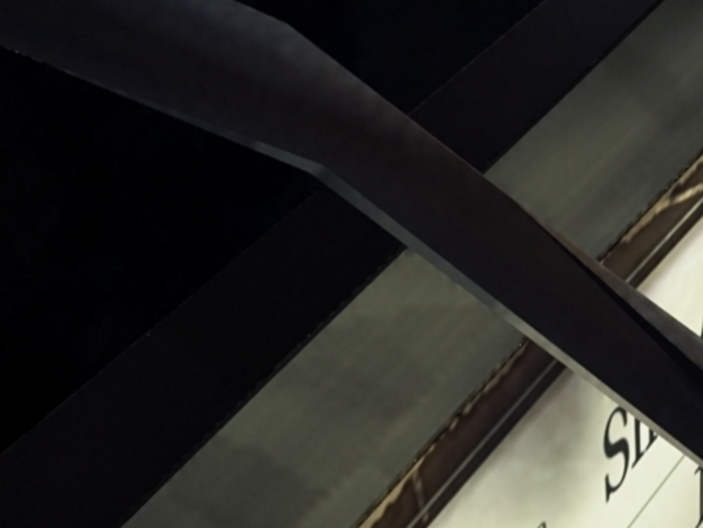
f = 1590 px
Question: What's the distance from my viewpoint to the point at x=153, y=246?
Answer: 47.0 cm.

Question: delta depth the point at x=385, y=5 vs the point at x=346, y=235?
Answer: 34.5 cm.

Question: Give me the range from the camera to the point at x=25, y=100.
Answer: 40.9 cm.

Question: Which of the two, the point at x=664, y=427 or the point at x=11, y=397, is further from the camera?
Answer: The point at x=11, y=397.

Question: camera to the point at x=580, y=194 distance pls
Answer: 12.7 cm.

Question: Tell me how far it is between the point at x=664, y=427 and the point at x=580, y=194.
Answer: 10.2 cm.

